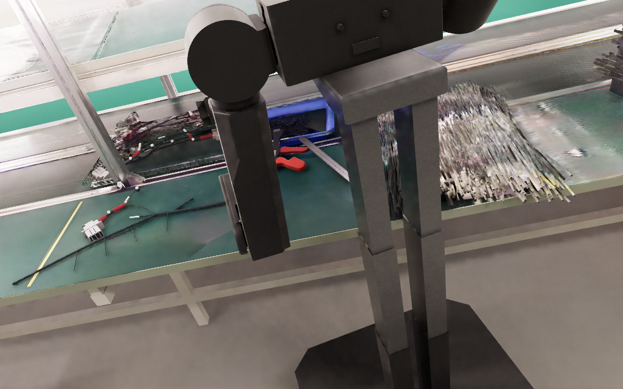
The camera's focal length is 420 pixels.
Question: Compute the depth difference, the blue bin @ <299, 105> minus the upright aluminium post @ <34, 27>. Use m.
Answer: Behind the upright aluminium post @ <34, 27>, at a greater camera distance, sits the blue bin @ <299, 105>, by 0.51 m.

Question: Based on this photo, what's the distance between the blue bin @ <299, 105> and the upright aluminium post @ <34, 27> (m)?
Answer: The 3D distance between the blue bin @ <299, 105> and the upright aluminium post @ <34, 27> comes to 0.86 m.

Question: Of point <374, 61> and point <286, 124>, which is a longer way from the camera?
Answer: From the camera's viewpoint, the farther of point <374, 61> and point <286, 124> is point <286, 124>.

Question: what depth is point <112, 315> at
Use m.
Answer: Point <112, 315> sits 1.79 m from the camera.

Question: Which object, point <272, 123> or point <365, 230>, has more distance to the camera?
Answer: Measured from the camera, the farther of point <272, 123> and point <365, 230> is point <272, 123>.

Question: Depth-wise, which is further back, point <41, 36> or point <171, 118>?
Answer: Given point <41, 36> and point <171, 118>, the farther one from the lens is point <171, 118>.

